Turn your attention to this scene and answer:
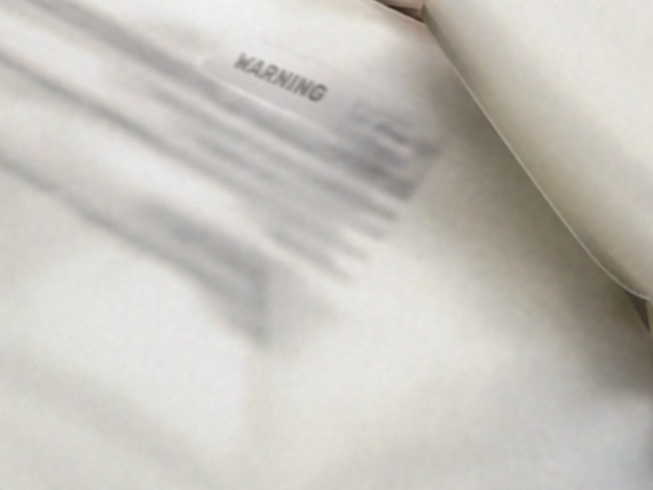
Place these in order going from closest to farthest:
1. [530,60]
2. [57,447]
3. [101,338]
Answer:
[57,447] < [101,338] < [530,60]

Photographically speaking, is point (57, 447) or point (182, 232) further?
point (182, 232)

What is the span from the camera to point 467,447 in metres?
0.193

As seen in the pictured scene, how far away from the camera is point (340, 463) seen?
7.29 inches

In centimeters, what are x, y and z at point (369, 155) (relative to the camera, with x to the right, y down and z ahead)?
(1.6, -3.3, 26.0)

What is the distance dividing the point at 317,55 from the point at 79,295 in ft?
0.465

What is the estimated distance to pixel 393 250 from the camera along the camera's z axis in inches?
9.24

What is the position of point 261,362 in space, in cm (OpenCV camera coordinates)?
(-2.0, 3.6, 20.2)

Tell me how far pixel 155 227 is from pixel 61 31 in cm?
10.4

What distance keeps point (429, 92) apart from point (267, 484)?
17.3cm

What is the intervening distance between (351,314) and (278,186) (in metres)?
0.058

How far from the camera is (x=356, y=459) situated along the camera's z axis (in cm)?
18.6

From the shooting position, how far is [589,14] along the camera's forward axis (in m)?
0.231

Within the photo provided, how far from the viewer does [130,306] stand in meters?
0.208

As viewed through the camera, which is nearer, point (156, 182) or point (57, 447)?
point (57, 447)

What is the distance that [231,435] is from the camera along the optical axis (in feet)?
0.612

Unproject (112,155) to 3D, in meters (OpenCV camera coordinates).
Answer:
(-0.077, -0.032, 0.243)

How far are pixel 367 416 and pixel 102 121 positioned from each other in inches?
5.77

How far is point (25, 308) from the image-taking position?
202mm

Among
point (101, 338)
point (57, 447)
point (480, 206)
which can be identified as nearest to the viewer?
point (57, 447)

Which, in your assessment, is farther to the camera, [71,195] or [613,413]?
[71,195]

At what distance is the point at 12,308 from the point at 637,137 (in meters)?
0.197

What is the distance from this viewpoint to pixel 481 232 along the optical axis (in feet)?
0.803
